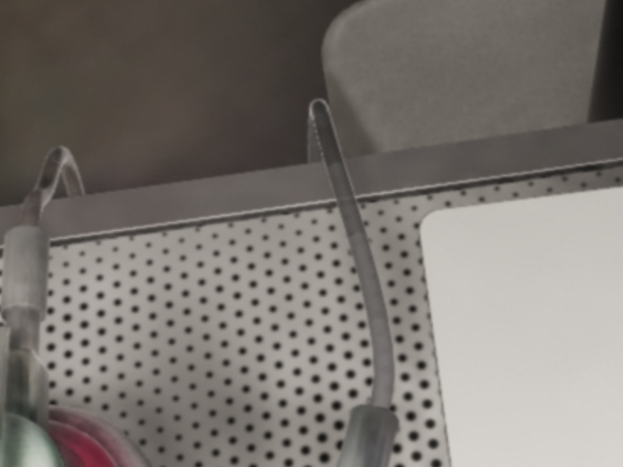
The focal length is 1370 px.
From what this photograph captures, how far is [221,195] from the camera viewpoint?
719 mm

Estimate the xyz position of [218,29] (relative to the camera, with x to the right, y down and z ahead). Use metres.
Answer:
(-0.117, -0.257, 1.727)

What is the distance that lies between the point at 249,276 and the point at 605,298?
0.639ft

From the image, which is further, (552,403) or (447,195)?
(447,195)

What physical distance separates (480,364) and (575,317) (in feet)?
0.148

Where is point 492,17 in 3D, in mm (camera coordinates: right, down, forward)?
(185, -220, 1397)

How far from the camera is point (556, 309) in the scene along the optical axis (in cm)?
58.1

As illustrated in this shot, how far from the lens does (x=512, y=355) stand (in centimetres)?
57.4

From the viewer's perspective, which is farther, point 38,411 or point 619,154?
point 619,154

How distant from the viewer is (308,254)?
2.295ft

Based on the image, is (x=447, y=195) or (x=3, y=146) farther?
(x=3, y=146)

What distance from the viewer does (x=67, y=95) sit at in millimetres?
1706

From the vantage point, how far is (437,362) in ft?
1.891

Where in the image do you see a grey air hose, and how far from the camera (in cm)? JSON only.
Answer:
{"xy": [380, 339], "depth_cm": 62.7}

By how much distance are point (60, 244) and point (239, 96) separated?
97.5cm

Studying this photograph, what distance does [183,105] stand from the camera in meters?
1.683

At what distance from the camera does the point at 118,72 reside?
1.714 metres

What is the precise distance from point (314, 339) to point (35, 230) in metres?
0.146
